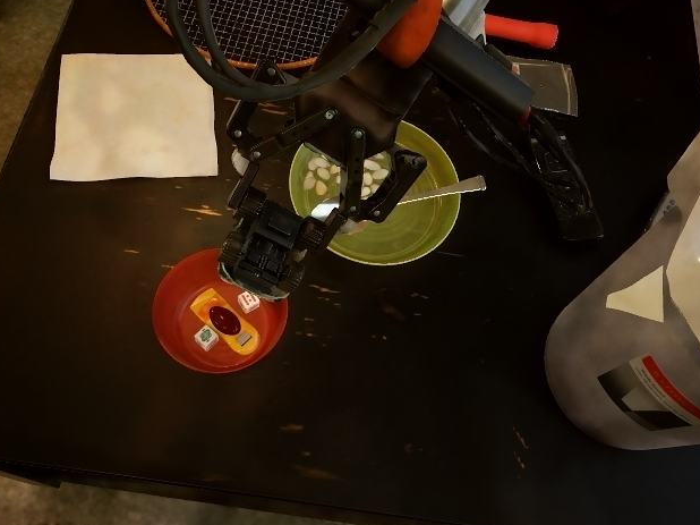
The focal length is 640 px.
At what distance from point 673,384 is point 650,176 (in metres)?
0.40

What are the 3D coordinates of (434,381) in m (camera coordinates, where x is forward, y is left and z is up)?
(0.626, -0.083, -0.116)

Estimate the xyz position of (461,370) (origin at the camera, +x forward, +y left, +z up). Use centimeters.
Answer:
(63.4, -11.1, -10.7)

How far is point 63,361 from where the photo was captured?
0.59m

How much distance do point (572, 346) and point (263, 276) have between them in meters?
0.29

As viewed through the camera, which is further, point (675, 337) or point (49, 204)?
point (49, 204)

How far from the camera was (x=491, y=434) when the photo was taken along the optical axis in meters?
0.61

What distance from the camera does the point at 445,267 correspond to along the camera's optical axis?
2.222ft

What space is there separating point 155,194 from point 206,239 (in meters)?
0.07

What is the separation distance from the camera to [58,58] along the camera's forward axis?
71.8 centimetres

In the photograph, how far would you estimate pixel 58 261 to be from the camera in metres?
0.62

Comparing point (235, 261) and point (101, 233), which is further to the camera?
point (101, 233)

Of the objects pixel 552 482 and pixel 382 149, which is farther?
pixel 552 482

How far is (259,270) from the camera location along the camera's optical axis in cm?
46.5

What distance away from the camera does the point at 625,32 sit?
2.805ft

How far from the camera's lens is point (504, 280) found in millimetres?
680

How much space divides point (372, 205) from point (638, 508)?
39.2 centimetres
